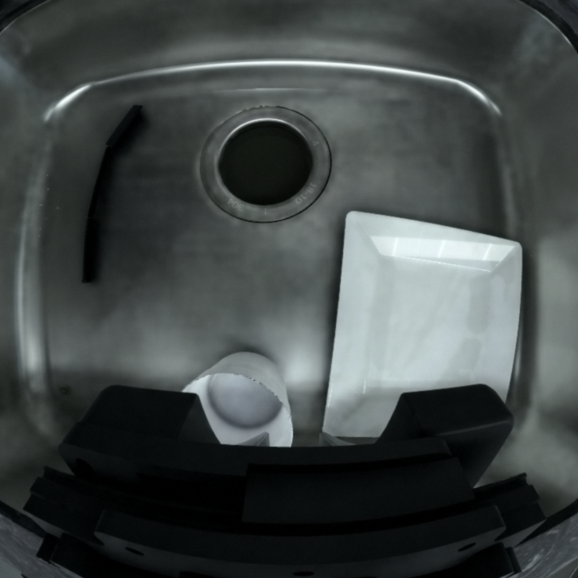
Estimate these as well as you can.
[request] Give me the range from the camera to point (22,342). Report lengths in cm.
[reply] 22.4 centimeters
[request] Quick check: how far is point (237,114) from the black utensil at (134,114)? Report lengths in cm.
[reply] 10.3 centimeters
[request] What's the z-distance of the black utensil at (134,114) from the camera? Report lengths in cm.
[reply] 23.2 centimeters
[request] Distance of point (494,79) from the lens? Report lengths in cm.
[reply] 21.1 centimeters
